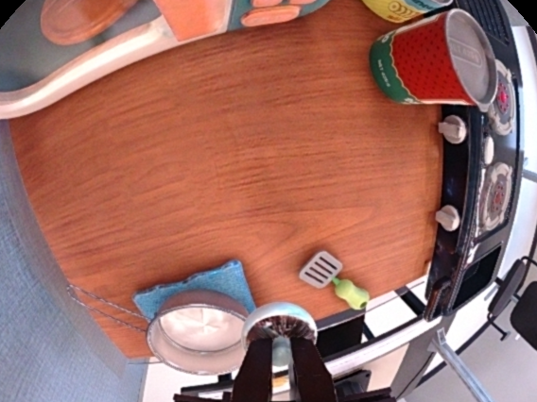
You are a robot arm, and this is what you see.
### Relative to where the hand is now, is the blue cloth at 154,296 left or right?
Left, as far as I can tell.

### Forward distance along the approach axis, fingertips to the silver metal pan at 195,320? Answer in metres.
Close to 0.067 metres.

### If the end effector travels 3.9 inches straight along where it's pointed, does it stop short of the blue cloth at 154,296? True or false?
False.

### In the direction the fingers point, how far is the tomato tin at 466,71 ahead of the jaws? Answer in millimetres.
13 millimetres in the pointing direction.

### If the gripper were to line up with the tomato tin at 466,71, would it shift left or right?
Right, that's it.

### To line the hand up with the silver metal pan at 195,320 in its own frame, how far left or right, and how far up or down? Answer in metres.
Go 0.072 metres to the left and 0.036 metres down.

